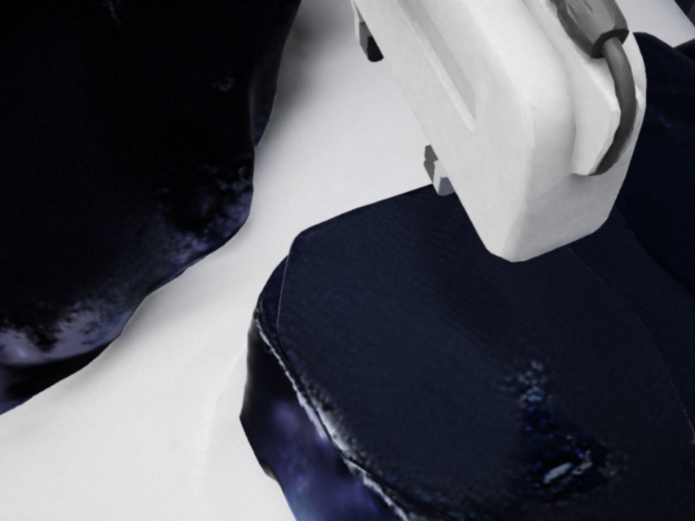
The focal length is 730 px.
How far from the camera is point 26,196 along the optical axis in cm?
38.5

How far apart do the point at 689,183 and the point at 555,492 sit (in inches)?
6.92

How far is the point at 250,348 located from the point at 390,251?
85 millimetres

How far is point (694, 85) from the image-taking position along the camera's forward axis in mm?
401

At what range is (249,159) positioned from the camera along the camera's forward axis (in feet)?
1.383

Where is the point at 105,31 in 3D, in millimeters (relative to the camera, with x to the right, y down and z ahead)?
(-128, -121, 385)

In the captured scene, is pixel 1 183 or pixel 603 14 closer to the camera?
pixel 603 14

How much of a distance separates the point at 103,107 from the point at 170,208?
6.5 cm

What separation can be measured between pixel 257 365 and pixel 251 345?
0.033ft

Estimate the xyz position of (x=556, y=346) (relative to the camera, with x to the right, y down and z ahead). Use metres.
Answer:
(0.097, 0.040, 0.339)

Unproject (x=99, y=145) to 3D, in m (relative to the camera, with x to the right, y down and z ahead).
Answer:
(-0.134, -0.062, 0.393)

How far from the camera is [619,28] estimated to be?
0.150 metres

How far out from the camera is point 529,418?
1.074 ft

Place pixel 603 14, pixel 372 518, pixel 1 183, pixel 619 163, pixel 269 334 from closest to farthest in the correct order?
pixel 603 14
pixel 619 163
pixel 372 518
pixel 269 334
pixel 1 183

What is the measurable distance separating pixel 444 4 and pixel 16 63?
270mm

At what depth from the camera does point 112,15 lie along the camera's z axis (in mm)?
386

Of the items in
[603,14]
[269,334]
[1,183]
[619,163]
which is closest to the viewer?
[603,14]

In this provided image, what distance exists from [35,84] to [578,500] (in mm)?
331

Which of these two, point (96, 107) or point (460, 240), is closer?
point (460, 240)

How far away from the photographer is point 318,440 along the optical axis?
1.098 feet

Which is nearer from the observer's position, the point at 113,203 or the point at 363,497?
the point at 363,497

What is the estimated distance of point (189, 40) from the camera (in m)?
0.407

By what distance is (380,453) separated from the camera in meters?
0.325
